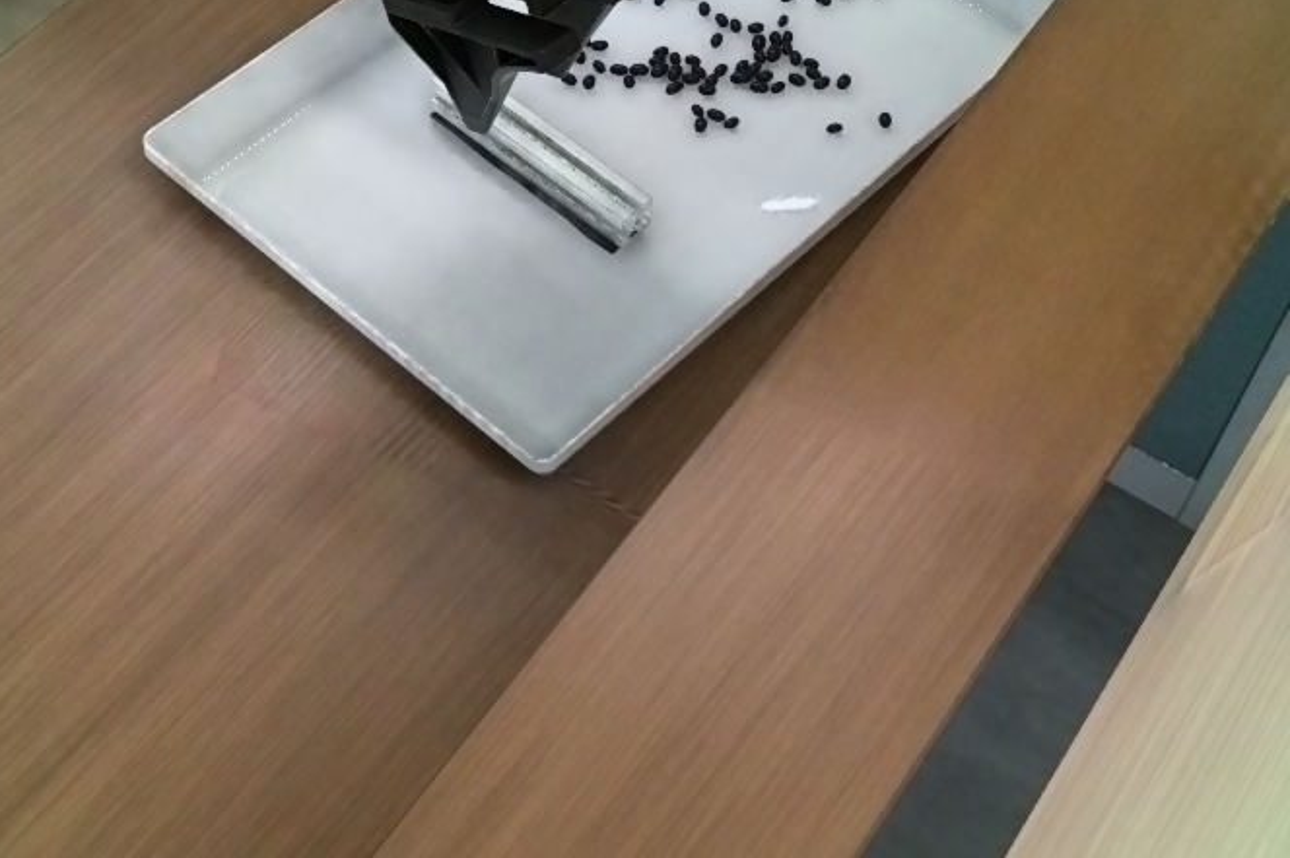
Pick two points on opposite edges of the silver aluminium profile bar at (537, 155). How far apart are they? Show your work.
Actual size ≈ 3.2 cm
Endpoints: (518, 182), (557, 129)
Apparent size = √((557 - 518)² + (182 - 129)²) = 66 px
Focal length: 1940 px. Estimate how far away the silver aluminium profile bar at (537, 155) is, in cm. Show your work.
Distance = focal length × actual size / apparent size = 1940 × 3.2 / 66 = 94.1 cm
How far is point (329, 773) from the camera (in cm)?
73.1
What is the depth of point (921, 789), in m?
1.534
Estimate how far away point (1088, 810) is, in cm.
58.6
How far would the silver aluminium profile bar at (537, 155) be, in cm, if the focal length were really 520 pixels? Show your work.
Distance = focal length × actual size / apparent size = 520 × 3.2 / 66 = 25.2 cm
